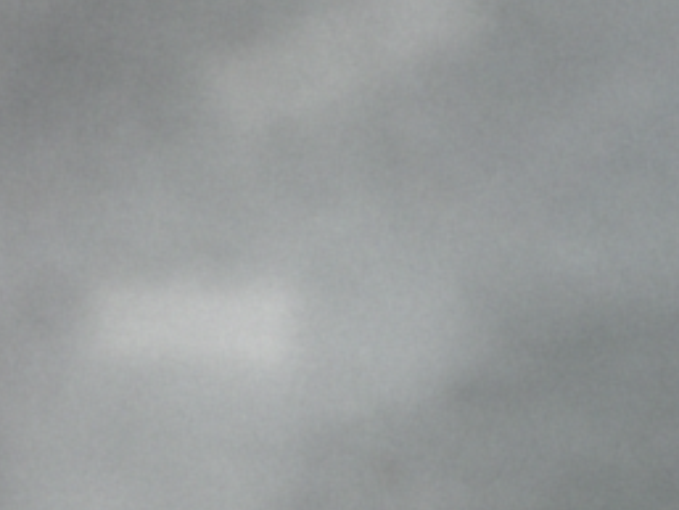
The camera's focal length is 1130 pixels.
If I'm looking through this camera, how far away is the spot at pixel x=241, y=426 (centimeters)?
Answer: 12.6 centimeters.
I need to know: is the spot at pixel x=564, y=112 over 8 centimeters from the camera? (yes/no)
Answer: Yes.
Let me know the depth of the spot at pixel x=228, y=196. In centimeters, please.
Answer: 12.3 centimeters.
